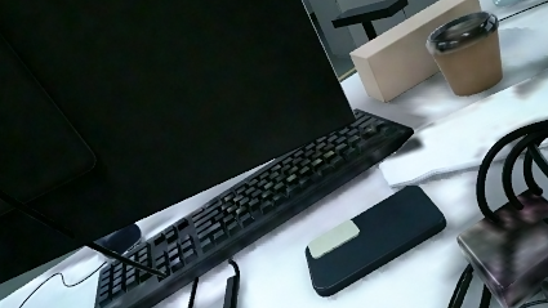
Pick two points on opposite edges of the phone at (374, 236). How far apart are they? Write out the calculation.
Physical span ≈ 12.6 cm
Edge pixels: (309, 275), (433, 202)
Apparent span = sqrt((433 - 309)^2 + (275 - 202)^2) = 144 px
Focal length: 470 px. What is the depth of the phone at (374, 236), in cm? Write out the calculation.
Distance from the camera = focal length * physical span / apparent span = 470 * 12.6 / 144 = 41.1 cm
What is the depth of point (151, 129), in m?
0.298
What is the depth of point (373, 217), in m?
0.436
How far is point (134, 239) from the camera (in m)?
0.670
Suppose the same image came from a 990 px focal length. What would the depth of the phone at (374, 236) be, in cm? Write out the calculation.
Distance from the camera = focal length * physical span / apparent span = 990 * 12.6 / 144 = 86.6 cm
